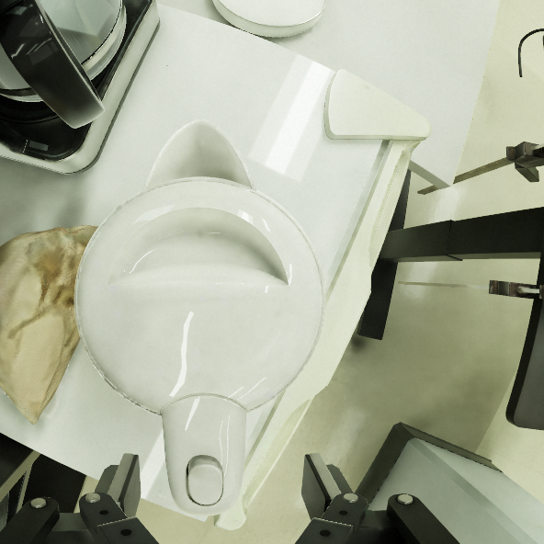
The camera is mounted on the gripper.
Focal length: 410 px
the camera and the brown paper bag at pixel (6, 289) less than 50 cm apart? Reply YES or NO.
YES
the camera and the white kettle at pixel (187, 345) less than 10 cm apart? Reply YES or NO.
NO
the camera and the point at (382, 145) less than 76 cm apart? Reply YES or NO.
YES
